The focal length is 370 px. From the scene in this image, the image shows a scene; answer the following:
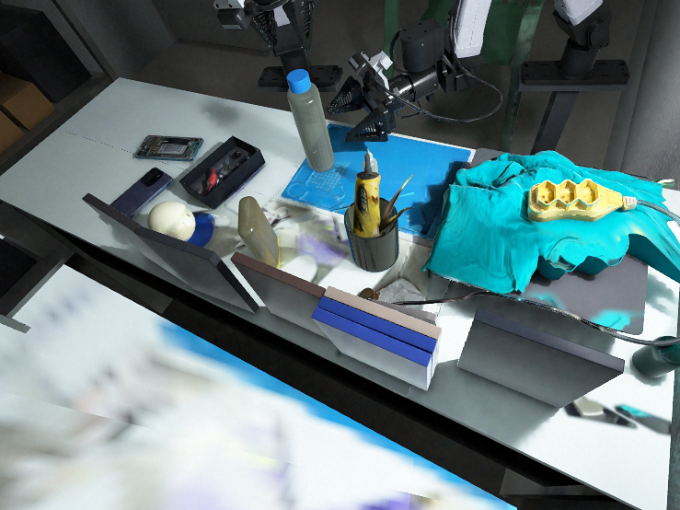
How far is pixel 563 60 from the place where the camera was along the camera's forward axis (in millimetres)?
763

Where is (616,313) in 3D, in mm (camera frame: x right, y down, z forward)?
(343, 73, 461)

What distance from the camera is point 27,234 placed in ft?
5.108

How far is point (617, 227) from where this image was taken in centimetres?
46.2

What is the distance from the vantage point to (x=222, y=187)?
2.465 ft

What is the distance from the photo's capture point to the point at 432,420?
2.265 feet

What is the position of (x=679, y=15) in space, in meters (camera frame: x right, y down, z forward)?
(1.085, -0.766, 1.191)

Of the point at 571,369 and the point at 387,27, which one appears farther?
the point at 387,27

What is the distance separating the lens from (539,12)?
4.138ft

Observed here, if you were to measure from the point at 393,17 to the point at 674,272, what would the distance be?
1419 millimetres

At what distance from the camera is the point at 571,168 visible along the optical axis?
1.744 ft

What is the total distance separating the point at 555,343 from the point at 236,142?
2.373ft

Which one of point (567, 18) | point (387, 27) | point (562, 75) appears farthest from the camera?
point (387, 27)

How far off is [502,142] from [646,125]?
56.7cm

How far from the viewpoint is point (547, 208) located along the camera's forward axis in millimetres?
473

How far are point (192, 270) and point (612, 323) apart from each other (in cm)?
56.6

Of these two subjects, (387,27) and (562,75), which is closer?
(562,75)

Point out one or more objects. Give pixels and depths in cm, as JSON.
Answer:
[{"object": "game case", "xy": [539, 376], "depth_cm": 42.1}, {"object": "purple phone", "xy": [150, 188], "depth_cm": 81.6}, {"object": "thin blue-edged box", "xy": [393, 362], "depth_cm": 42.6}]
